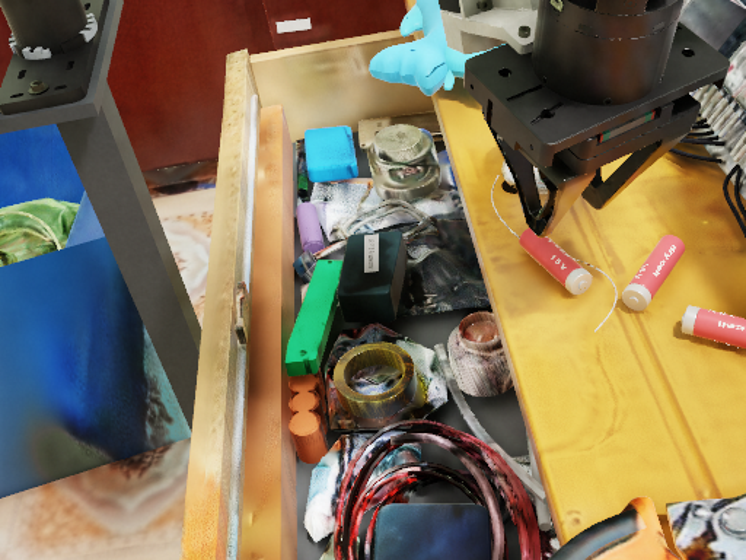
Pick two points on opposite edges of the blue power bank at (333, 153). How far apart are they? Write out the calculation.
Real span: about 4.4 cm
Opposite edges: (306, 156), (353, 151)
Span in pixels = sqrt((353 - 306)^2 + (156 - 151)^2) = 47 px
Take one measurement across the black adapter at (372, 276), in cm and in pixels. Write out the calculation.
Real span: about 4.8 cm
Opposite edges: (341, 270), (403, 282)
Span in pixels = sqrt((403 - 341)^2 + (282 - 270)^2) = 63 px
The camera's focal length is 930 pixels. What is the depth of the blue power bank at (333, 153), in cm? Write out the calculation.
Distance = focal length * real span / span in pixels = 930 * 4.4 / 47 = 87.1 cm
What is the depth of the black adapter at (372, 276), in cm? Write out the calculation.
Distance = focal length * real span / span in pixels = 930 * 4.8 / 63 = 70.9 cm
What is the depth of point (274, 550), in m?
0.515
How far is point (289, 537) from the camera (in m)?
0.548
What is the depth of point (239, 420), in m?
0.548
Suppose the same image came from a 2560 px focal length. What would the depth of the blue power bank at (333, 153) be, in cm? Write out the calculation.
Distance = focal length * real span / span in pixels = 2560 * 4.4 / 47 = 239.7 cm
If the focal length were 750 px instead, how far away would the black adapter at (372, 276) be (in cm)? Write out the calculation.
Distance = focal length * real span / span in pixels = 750 * 4.8 / 63 = 57.1 cm
